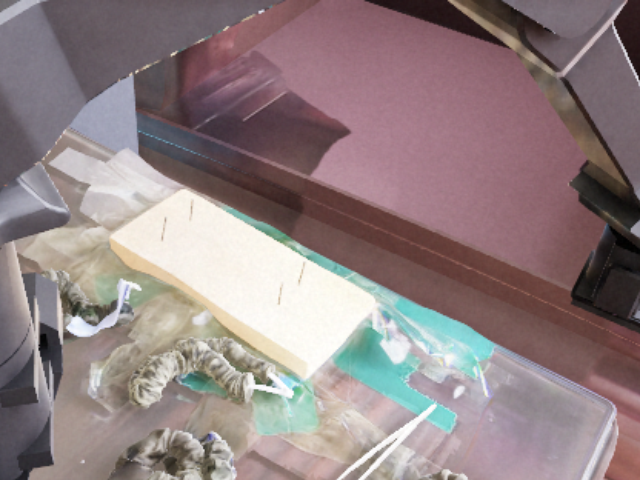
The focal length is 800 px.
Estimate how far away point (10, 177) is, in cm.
23.6
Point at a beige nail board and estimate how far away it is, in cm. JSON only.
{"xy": [250, 300], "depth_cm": 55.0}
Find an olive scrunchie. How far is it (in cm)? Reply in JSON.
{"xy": [180, 360], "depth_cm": 51.2}
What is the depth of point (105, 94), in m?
0.846
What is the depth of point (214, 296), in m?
0.550
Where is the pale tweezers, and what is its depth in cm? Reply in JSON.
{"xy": [419, 419], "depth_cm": 50.5}
